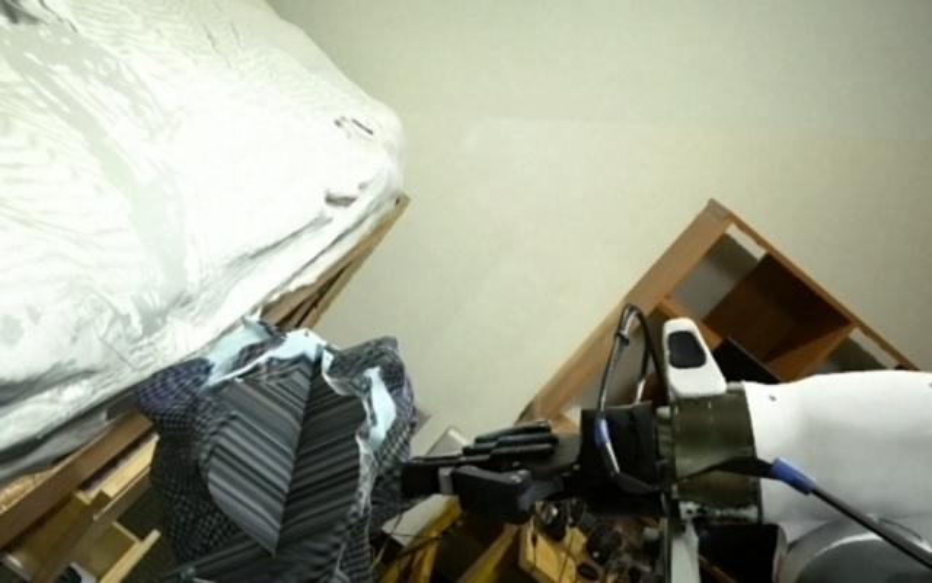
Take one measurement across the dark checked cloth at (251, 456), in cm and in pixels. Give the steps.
Actual size ≈ 18.9 cm
Endpoints: (150, 471), (413, 433)
Size in pixels = sqrt((413 - 150)^2 + (471 - 433)^2) = 266 px
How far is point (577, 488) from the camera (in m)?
0.505
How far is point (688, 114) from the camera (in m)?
2.207
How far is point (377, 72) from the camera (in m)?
2.257
